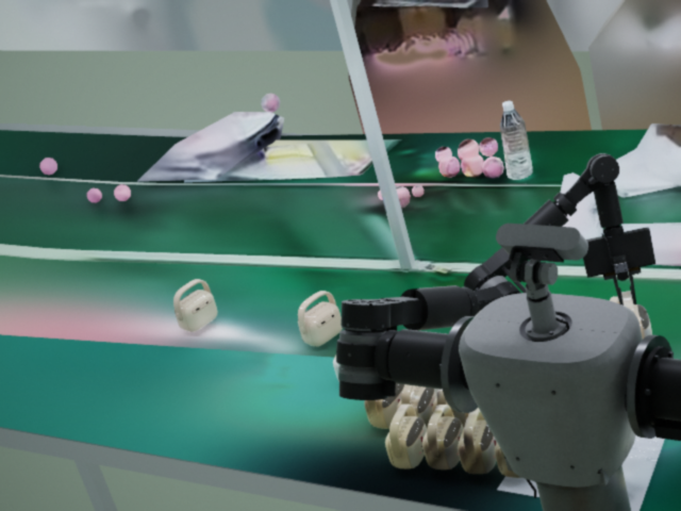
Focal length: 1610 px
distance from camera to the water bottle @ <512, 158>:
4.5 m.
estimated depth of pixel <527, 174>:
4.5 m.
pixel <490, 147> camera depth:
4.5 m.
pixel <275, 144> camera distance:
5.0 m.
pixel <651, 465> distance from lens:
3.3 m.
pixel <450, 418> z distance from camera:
3.5 m.
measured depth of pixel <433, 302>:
3.1 m.
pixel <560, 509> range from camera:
2.9 m.
